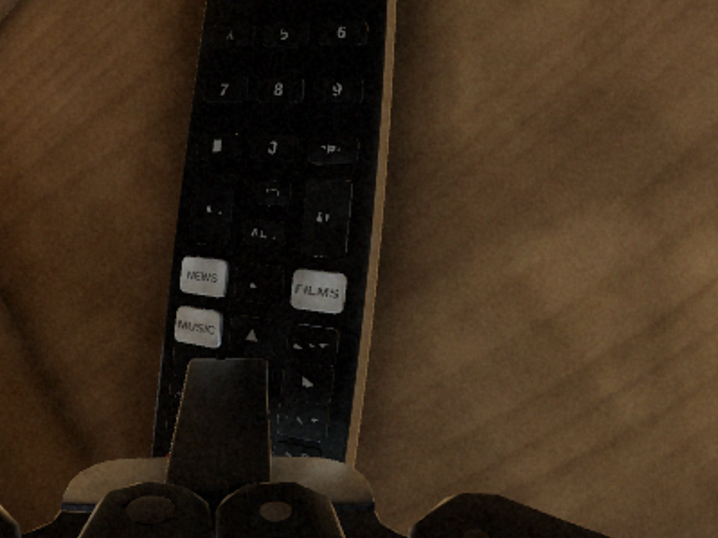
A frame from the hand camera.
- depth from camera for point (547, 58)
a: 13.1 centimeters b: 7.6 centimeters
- a: 13.1 centimeters
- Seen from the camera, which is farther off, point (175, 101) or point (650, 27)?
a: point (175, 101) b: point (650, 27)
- a: point (175, 101)
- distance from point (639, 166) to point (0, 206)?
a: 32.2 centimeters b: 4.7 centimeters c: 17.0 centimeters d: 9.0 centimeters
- c: 17.0 centimeters
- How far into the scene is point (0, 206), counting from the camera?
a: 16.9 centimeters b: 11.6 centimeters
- a: 16.9 centimeters
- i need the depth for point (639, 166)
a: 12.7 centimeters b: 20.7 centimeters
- a: 12.7 centimeters
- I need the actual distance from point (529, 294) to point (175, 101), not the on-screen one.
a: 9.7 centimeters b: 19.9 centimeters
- a: 9.7 centimeters
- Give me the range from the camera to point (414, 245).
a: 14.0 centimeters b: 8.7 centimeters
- a: 14.0 centimeters
